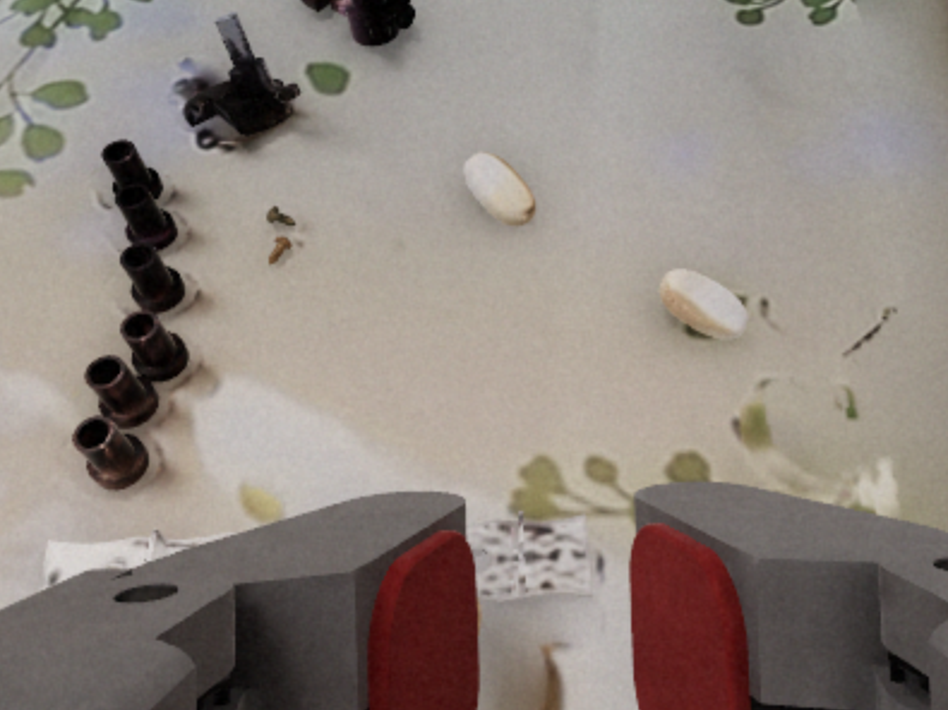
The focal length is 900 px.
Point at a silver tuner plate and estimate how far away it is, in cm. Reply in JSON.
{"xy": [550, 567], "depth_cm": 16.9}
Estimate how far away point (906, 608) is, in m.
0.08
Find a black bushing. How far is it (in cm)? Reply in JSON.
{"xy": [150, 274], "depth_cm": 19.6}
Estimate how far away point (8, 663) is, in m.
0.07
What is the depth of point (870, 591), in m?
0.10
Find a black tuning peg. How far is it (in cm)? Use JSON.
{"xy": [375, 17], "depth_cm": 24.6}
